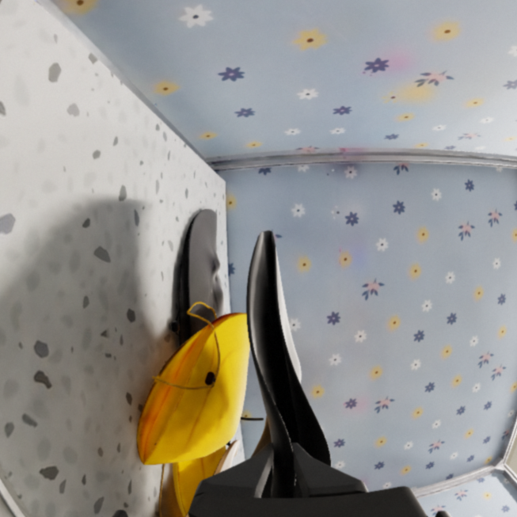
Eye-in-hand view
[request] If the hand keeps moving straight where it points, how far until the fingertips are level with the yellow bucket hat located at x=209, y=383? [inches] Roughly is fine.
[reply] 8 inches
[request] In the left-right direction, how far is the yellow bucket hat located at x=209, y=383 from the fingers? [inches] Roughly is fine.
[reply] left 4 inches
